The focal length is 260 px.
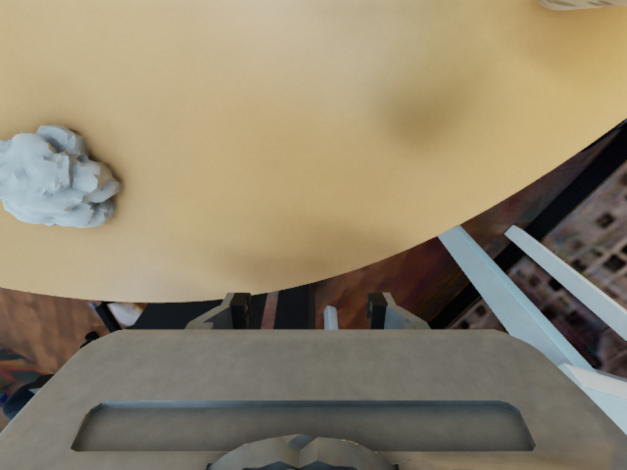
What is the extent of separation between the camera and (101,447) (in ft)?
0.26

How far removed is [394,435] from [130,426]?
0.279 ft

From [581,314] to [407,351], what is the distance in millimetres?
1141

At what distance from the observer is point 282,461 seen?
2.47 inches

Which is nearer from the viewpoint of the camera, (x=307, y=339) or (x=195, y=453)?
(x=195, y=453)

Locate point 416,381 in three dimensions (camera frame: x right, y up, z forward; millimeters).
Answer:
(39, -55, 98)

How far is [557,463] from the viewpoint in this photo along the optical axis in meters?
0.07

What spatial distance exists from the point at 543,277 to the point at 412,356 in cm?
122.6

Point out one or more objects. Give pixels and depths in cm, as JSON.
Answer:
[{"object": "white crumpled tissue", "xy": [66, 193], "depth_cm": 18.5}]

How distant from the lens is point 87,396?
0.305 ft

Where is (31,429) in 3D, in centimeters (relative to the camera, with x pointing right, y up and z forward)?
(-8.8, -6.1, 8.2)

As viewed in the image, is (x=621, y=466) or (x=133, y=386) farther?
(x=133, y=386)

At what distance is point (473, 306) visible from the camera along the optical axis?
4.072 ft

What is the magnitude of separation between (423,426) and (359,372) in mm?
26

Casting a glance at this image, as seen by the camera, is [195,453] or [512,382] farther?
[512,382]

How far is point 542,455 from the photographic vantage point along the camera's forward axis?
0.07 m

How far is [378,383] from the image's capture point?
0.320ft

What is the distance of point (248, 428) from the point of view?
8.5 centimetres
